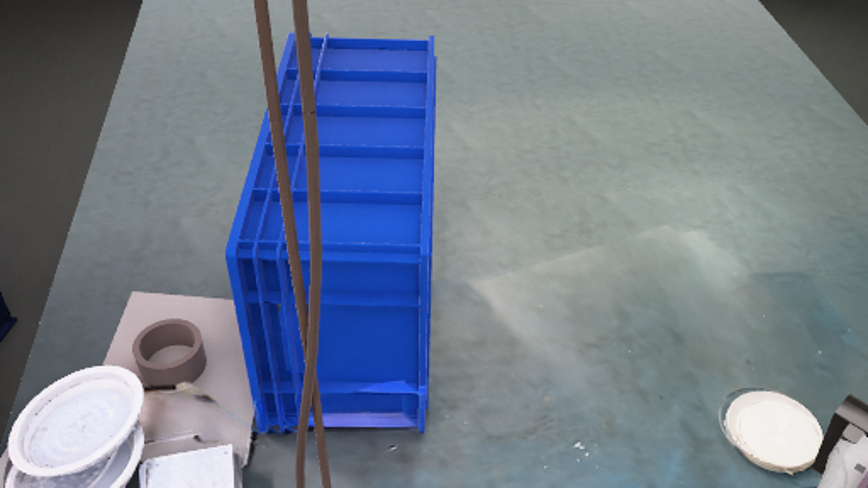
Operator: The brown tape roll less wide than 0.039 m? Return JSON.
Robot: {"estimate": false}
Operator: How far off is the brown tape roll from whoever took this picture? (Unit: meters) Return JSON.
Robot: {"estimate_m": 1.23}
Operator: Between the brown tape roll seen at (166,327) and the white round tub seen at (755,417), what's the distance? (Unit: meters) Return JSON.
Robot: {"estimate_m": 0.83}
